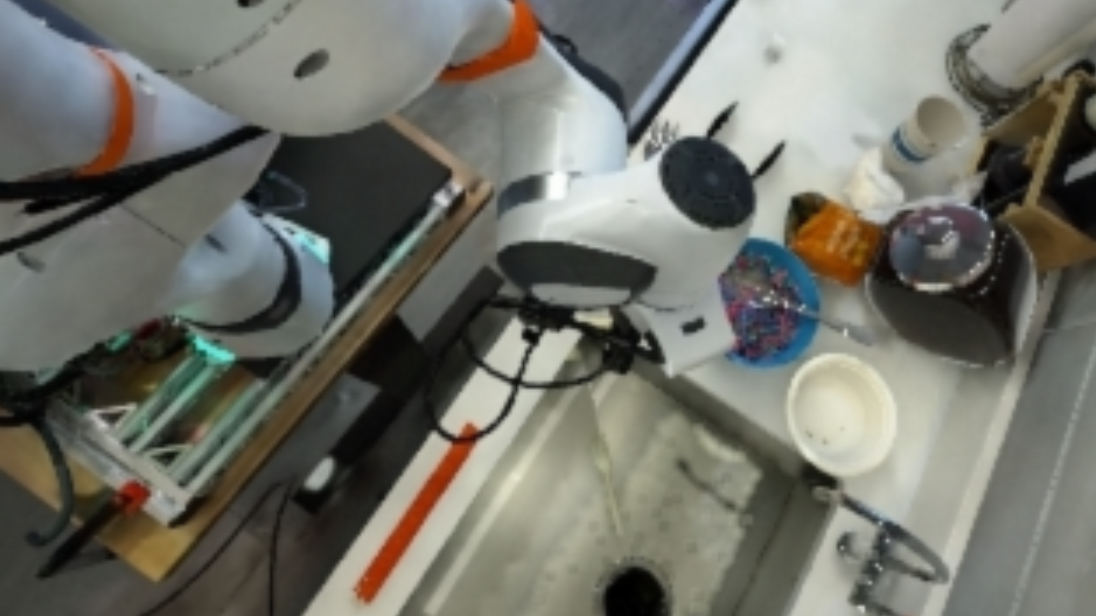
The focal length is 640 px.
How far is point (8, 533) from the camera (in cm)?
136.2
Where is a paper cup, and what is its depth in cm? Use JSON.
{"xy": [929, 127], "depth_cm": 99.5}
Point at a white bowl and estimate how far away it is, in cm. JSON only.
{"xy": [838, 432], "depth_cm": 87.7}
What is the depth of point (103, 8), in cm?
19.7
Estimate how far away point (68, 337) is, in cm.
41.7
